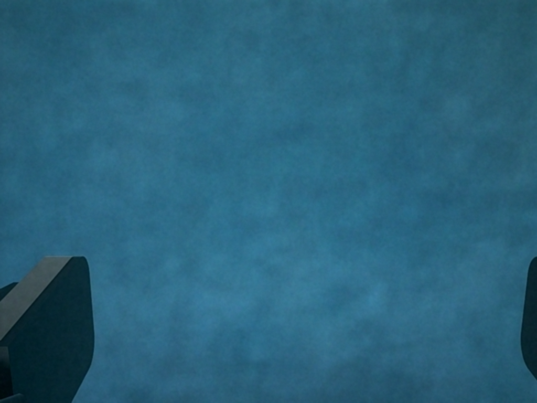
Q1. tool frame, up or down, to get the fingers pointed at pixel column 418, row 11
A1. Up.

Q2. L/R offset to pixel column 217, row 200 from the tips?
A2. Left by 1.0 in.

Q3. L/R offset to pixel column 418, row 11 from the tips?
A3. Right by 1.7 in.

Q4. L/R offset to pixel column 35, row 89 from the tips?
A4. Left by 3.4 in.

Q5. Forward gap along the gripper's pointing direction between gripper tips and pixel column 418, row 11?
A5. 4.1 in.

